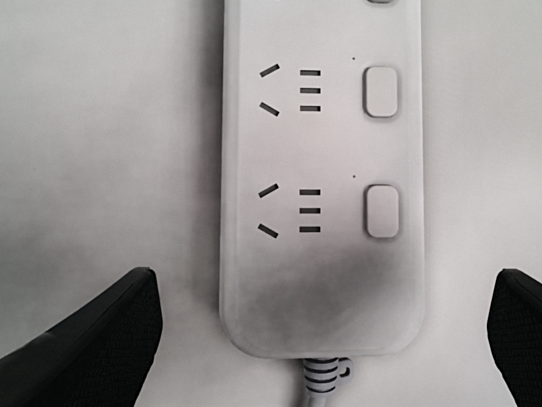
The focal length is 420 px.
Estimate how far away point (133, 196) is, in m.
0.167
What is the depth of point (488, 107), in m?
0.180
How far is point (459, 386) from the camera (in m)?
0.171
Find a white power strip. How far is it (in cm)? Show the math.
Position in the image: (358, 250)
Edge pixels: (221, 160), (423, 160)
Size in the image = 423 - 221 = 202 px
Physical size ~ 7.1 cm
Depth = focal length * physical size / size in the image = 420 * 7.1 / 202 = 14.8 cm
